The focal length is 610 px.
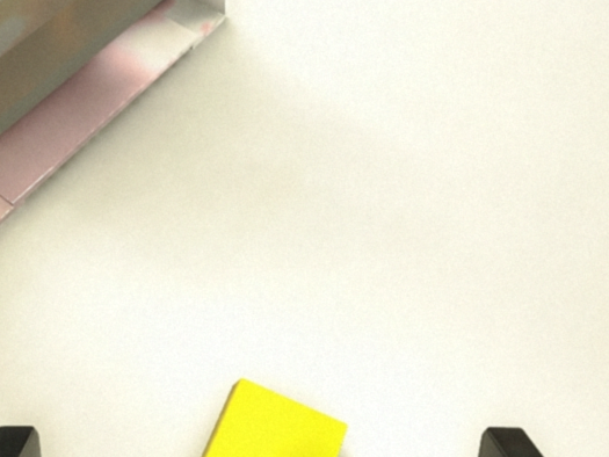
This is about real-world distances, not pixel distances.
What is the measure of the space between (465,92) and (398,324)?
8.4cm

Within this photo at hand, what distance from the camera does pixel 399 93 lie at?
0.647 feet

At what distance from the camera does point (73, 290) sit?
0.148 metres

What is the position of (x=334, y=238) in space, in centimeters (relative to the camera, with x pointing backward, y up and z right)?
(-16.7, -0.3, 0.7)

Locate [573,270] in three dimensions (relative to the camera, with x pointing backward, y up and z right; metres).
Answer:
(-0.171, -0.011, 0.069)

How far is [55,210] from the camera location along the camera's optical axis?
0.160 m

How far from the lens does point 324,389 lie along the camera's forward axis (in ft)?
0.474

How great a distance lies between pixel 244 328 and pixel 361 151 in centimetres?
6.6

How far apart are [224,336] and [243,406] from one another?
0.078 ft

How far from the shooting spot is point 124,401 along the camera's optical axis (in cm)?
13.6

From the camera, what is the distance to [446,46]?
0.210 m

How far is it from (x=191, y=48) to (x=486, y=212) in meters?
0.103

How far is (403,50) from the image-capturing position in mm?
207

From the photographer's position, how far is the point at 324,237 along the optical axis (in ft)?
0.546

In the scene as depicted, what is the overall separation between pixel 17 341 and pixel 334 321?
0.078 meters

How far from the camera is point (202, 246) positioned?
0.525 ft

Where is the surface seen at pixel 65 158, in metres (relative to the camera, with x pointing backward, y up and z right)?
(-0.166, 0.020, -0.067)

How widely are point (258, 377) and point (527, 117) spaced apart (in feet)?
0.383
